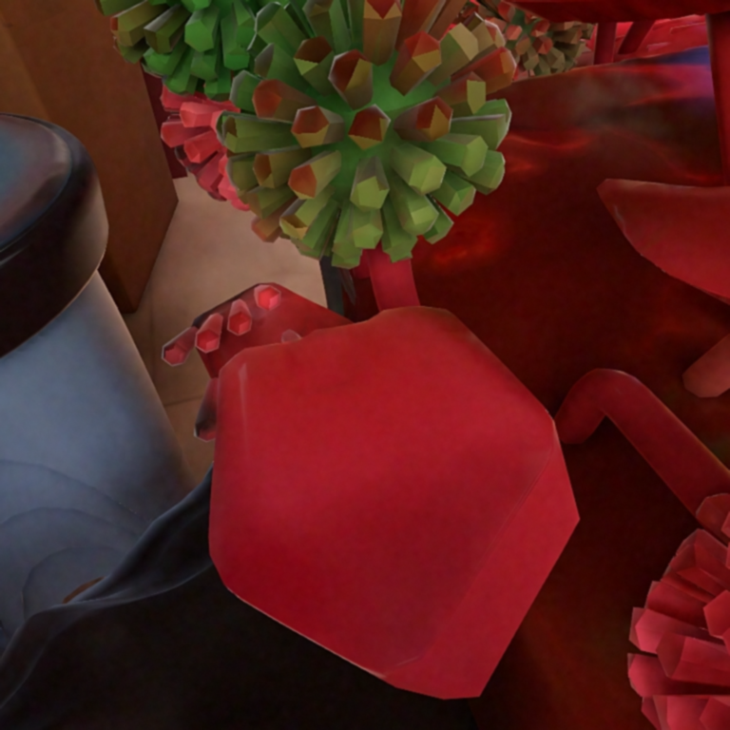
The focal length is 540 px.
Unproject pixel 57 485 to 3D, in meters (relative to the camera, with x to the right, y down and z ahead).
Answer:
(-0.185, 0.072, 0.326)

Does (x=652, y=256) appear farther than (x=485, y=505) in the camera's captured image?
Yes

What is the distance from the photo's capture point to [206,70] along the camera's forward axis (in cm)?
16.8

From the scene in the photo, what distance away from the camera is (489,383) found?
0.100 meters

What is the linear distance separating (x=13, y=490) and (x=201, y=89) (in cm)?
25.2

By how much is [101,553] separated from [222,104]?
32.8 centimetres

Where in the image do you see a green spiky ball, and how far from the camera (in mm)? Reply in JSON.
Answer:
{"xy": [312, 174], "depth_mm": 121}

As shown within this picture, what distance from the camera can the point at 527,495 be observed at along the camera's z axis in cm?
8.7

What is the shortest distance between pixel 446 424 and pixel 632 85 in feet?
0.957

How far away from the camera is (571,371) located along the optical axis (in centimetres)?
19.4

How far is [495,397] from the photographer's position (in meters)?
0.097

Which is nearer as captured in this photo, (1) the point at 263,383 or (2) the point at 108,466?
(1) the point at 263,383

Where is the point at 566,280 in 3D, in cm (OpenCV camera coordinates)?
(8.0, -3.3, 21.5)

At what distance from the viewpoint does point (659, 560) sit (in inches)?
6.31

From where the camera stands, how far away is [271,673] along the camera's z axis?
172 millimetres

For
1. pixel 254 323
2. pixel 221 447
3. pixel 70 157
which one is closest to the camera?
pixel 221 447

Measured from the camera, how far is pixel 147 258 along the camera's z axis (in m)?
0.833

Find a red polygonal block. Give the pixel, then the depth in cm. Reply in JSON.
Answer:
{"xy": [421, 564], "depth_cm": 8.1}

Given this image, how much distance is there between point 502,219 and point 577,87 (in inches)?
4.87
